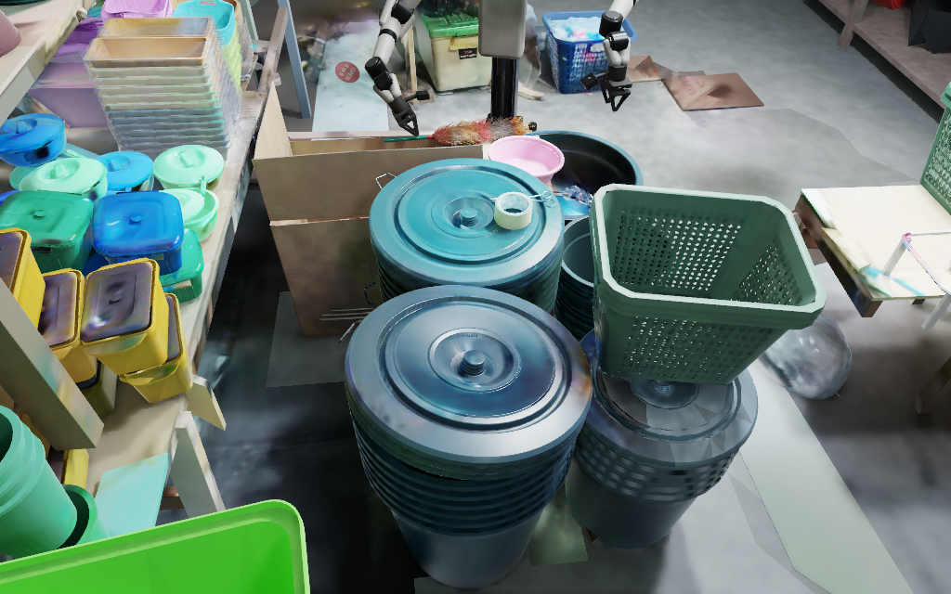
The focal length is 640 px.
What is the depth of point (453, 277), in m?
1.52
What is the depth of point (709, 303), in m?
1.22
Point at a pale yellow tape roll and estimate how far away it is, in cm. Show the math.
Pixel: (507, 217)
Edges: (495, 209), (532, 212)
Size in the image = sqrt((532 - 495)**2 + (212 - 209)**2) = 37 px
Real size ~ 9.3 cm
Distance = focal length * real size / size in the image = 640 * 9.3 / 37 = 160.9 cm
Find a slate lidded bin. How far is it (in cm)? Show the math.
Pixel: (507, 424)
Edges: (346, 351), (591, 400)
Size in the image = sqrt((591 - 346)**2 + (400 - 351)**2) = 250 px
Real size ~ 49.1 cm
Distance = focal length * real size / size in the image = 640 * 49.1 / 250 = 125.7 cm
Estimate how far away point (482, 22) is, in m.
2.35
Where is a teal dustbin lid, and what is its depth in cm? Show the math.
Pixel: (402, 237)
Edges: (368, 217), (564, 227)
Size in the image = sqrt((564 - 368)**2 + (227 - 217)**2) = 196 px
Real size ~ 50.3 cm
Distance = focal length * real size / size in the image = 640 * 50.3 / 196 = 164.2 cm
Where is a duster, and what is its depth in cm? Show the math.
Pixel: (478, 132)
Edges: (383, 139), (528, 127)
Size in the image = sqrt((528 - 383)**2 + (139 - 127)**2) = 145 px
Real size ~ 51.6 cm
Distance = focal length * real size / size in the image = 640 * 51.6 / 145 = 227.8 cm
